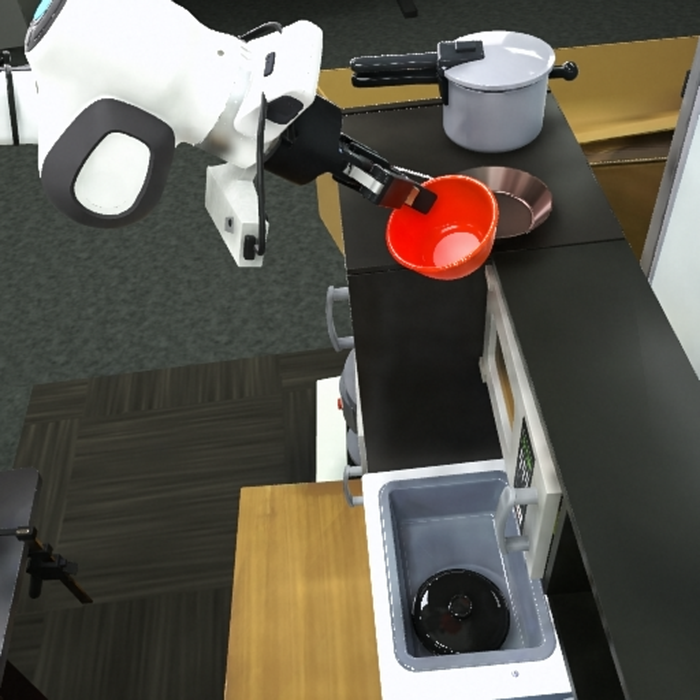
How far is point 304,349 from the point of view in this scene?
2.426 meters

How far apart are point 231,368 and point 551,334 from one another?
1795 millimetres

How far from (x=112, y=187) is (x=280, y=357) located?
1846mm

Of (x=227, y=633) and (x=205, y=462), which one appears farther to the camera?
(x=205, y=462)

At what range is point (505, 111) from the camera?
0.840 metres

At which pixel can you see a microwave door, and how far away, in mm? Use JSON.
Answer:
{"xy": [503, 384], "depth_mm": 795}

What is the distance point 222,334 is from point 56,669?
1.109 meters

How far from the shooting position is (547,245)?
76.9cm

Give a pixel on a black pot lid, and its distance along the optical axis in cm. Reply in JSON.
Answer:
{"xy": [469, 622], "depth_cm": 94.1}

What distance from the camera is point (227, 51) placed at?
561 millimetres

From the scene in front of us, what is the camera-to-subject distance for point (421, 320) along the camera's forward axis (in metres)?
0.836

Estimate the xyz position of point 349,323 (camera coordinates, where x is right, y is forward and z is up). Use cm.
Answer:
(-0.2, 249.0, 8.7)

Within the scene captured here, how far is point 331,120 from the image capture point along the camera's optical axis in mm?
616

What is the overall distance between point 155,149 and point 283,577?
1.131 meters

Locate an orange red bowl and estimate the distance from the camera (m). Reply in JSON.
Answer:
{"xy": [447, 245], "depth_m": 0.724}

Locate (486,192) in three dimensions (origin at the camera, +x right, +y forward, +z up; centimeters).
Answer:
(12.0, 67.3, 14.0)

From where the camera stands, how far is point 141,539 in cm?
200.1

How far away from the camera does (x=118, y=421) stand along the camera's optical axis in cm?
228.2

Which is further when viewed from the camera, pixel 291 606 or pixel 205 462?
pixel 205 462

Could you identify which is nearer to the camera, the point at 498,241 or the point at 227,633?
the point at 498,241
